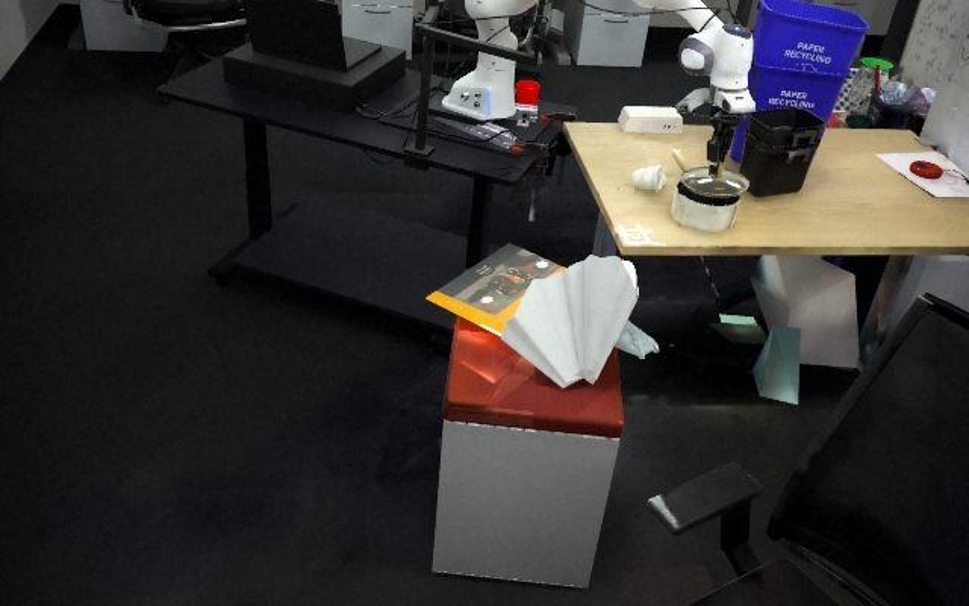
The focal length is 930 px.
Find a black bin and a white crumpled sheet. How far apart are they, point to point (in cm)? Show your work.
Black bin: at (777, 174), depth ≈ 248.8 cm
White crumpled sheet: at (574, 306), depth ≈ 204.9 cm
Gap in the image plane ≈ 68.3 cm
Depth gap = 248.8 - 204.9 = 43.9 cm
Distance = sqrt(gap in the image plane^2 + depth gap^2) = sqrt(68.3^2 + 43.9^2) = 81.2 cm
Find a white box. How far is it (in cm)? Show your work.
Location: (644, 121)
Edge pixels: (617, 119), (682, 119)
Size in pixels = 682 - 617 = 65 px
Actual size ≈ 19.6 cm
Distance = focal length * actual size / size in pixels = 930 * 19.6 / 65 = 280.4 cm
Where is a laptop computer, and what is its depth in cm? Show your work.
Location: (305, 37)
Edge pixels: (245, 17), (381, 47)
Size in pixels = sqrt((381 - 245)^2 + (47 - 17)^2) = 139 px
Actual size ≈ 43.7 cm
Distance = focal length * actual size / size in pixels = 930 * 43.7 / 139 = 292.4 cm
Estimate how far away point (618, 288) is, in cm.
197.1
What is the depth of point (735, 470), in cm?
185.2
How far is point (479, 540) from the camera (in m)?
2.239
